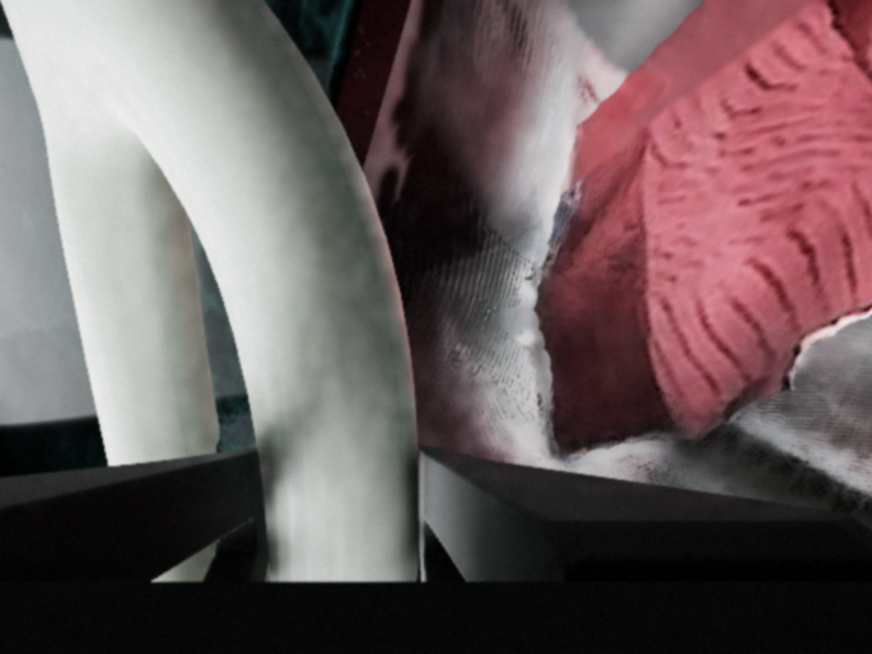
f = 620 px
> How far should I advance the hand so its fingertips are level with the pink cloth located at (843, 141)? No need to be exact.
Still 10 cm.
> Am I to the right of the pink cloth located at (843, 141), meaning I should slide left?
No.
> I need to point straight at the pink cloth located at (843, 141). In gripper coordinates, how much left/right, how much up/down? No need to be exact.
Move 14 cm to the right and 6 cm up.
